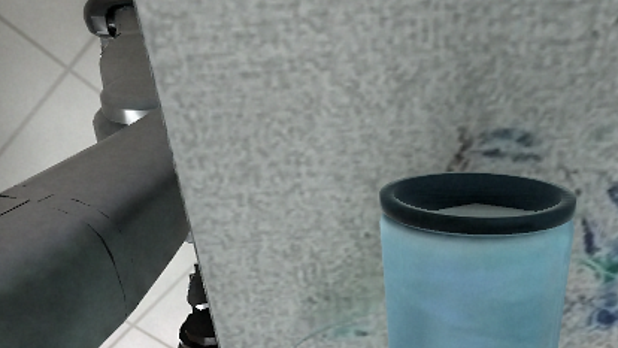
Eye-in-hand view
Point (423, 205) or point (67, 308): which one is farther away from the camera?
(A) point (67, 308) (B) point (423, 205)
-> (A) point (67, 308)
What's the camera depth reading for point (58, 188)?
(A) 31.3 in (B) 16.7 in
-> (B) 16.7 in
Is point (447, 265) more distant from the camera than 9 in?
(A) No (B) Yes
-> (A) No
